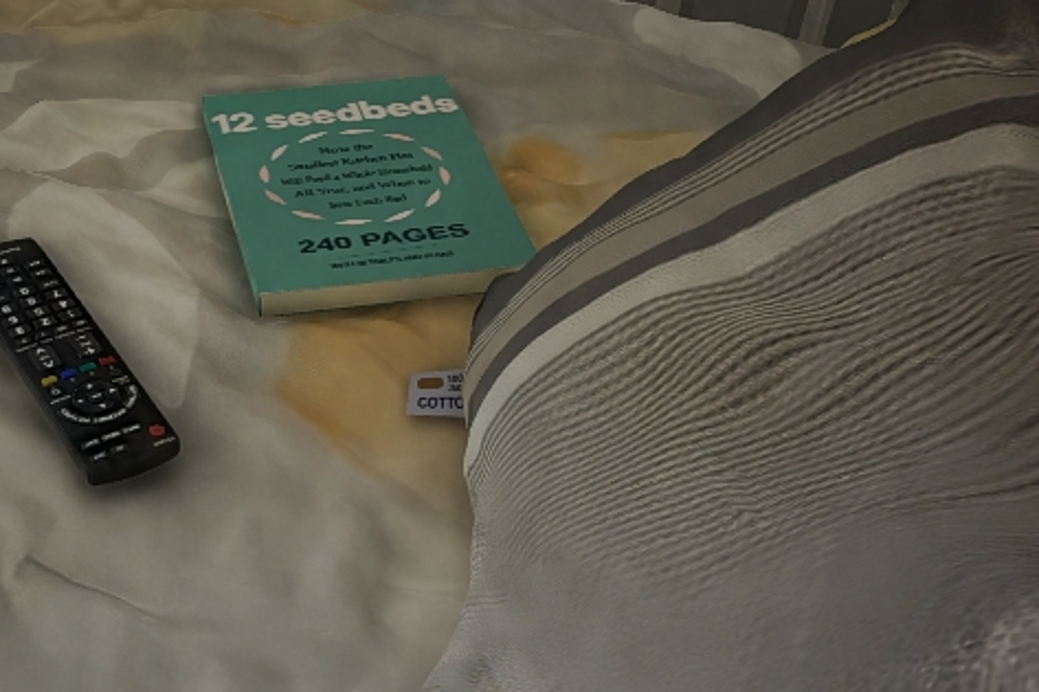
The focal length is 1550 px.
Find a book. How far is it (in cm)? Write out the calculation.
Location: (350, 227)
Endpoints: (228, 207), (496, 177)
Size in pixels = sqrt((496 - 228)^2 + (207 - 177)^2) = 270 px
Physical size: about 16.8 cm
Depth = focal length * physical size / size in pixels = 1550 * 16.8 / 270 = 96.4 cm
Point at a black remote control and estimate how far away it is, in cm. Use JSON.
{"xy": [5, 295], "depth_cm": 85.2}
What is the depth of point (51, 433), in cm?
79.2
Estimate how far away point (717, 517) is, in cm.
51.4
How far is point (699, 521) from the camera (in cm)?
51.7
